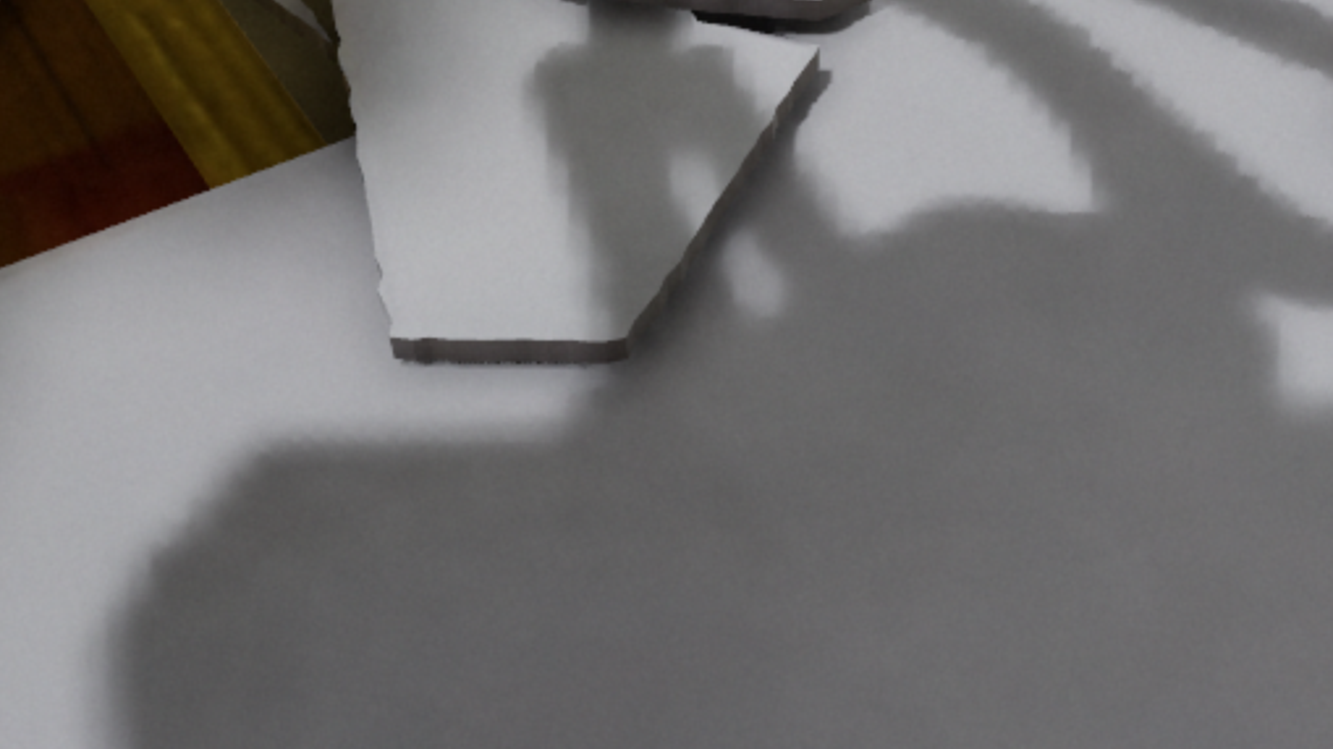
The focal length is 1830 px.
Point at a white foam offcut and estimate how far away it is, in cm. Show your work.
Position in the image: (616, 124)
Opposite edges: (356, 133), (772, 139)
Size in pixels = sqrt((772 - 356)^2 + (139 - 133)^2) = 416 px
True size ≈ 6.4 cm
Depth = focal length * true size / size in pixels = 1830 * 6.4 / 416 = 28.2 cm
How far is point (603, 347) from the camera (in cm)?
25.4
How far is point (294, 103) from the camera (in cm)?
30.4
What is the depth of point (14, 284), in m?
0.265
